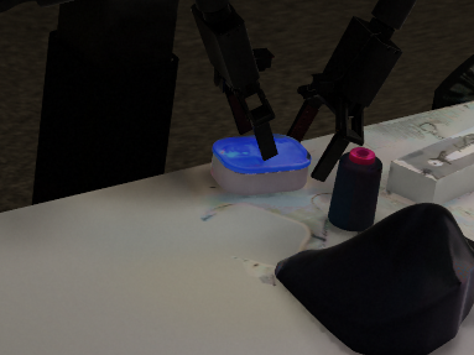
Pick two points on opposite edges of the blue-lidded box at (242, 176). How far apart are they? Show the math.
Actual span ≈ 13.3 cm
Edges: (210, 172), (304, 185)
Apparent span = √((304 - 210)² + (185 - 172)²) = 95 px
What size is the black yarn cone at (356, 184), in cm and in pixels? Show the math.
Actual span ≈ 11.7 cm
Edges: (349, 231), (362, 147)
Apparent span = √((362 - 349)² + (231 - 147)²) = 85 px
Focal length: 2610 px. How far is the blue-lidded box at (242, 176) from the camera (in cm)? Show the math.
Depth = focal length × actual span / apparent span = 2610 × 13.3 / 95 = 365.4 cm
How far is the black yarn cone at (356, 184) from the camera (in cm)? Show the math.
Depth = focal length × actual span / apparent span = 2610 × 11.7 / 85 = 359.3 cm
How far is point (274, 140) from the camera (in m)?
3.61
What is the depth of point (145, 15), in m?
4.00
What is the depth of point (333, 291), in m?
3.37
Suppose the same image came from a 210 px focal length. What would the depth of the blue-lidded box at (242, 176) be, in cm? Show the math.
Depth = focal length × actual span / apparent span = 210 × 13.3 / 95 = 29.4 cm
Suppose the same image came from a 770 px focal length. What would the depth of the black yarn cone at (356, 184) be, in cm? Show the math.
Depth = focal length × actual span / apparent span = 770 × 11.7 / 85 = 106.0 cm
